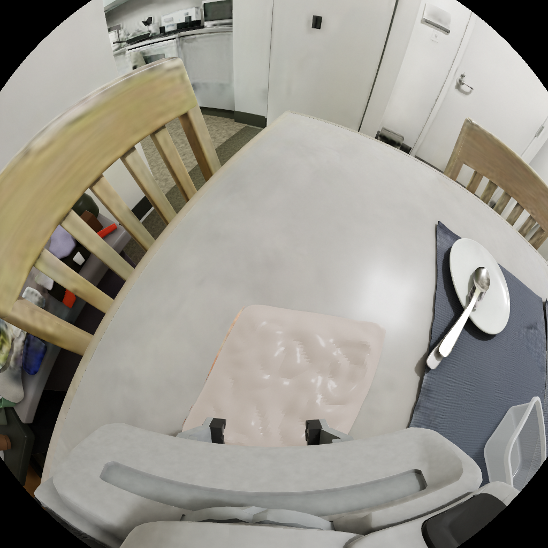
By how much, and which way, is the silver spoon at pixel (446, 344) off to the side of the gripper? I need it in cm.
17.5 cm right or so.
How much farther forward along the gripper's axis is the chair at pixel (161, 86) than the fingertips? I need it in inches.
Estimated 0.9 in.
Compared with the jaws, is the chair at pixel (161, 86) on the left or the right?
I'm going with left.
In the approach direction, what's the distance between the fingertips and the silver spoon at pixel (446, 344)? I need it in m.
The silver spoon at pixel (446, 344) is 0.018 m ahead.
